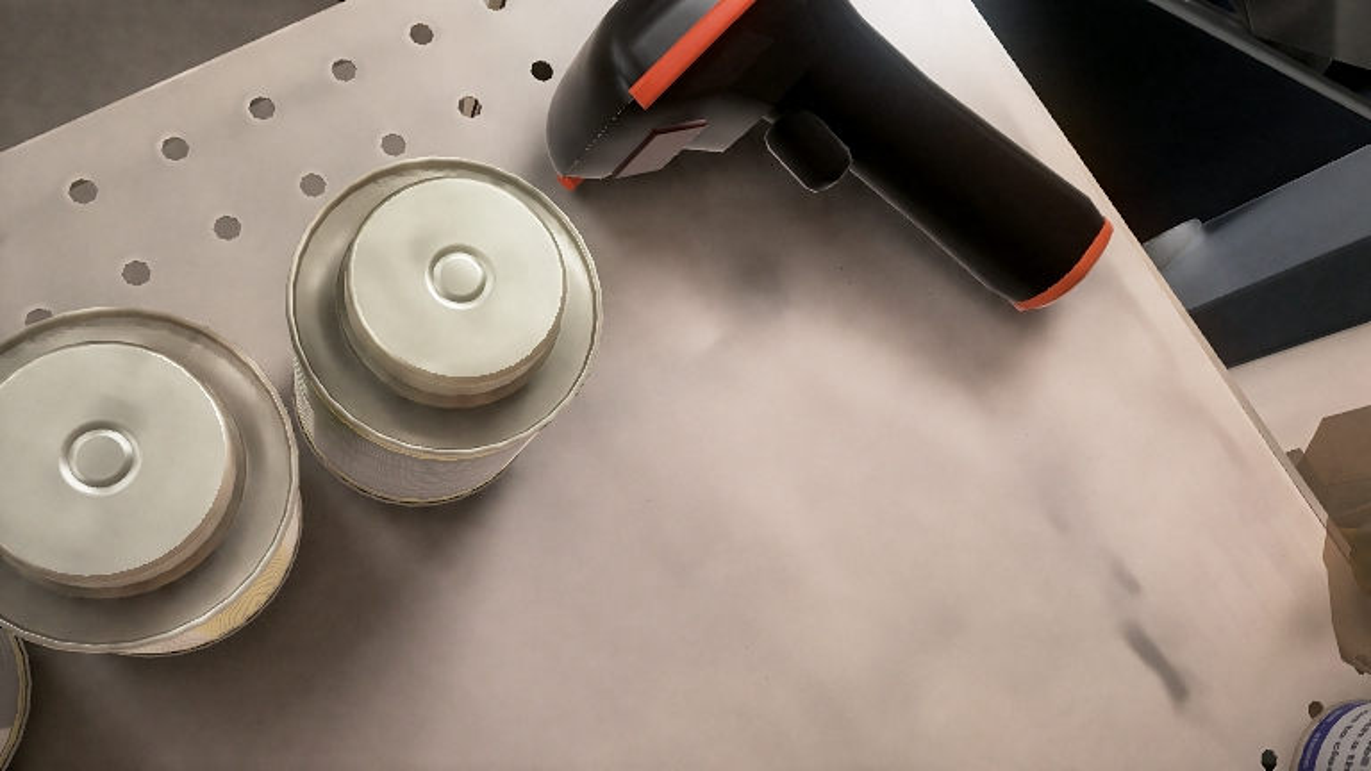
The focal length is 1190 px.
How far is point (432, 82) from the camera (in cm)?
34.4
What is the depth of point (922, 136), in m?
0.34
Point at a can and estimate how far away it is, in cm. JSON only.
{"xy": [172, 489], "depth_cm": 20.9}
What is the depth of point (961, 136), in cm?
35.0
